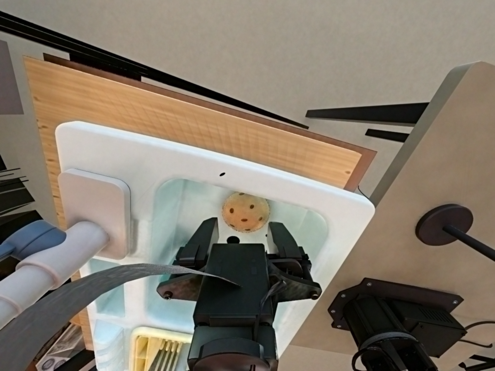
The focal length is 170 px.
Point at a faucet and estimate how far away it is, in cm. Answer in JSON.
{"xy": [94, 193], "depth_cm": 13.2}
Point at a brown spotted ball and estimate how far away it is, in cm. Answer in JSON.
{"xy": [250, 216], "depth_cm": 17.5}
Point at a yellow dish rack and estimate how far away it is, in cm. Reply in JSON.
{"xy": [150, 339], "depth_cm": 21.3}
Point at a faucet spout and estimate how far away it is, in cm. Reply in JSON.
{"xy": [44, 259], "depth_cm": 10.9}
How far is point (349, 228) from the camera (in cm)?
15.0
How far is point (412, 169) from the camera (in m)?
0.23
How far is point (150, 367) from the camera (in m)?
0.27
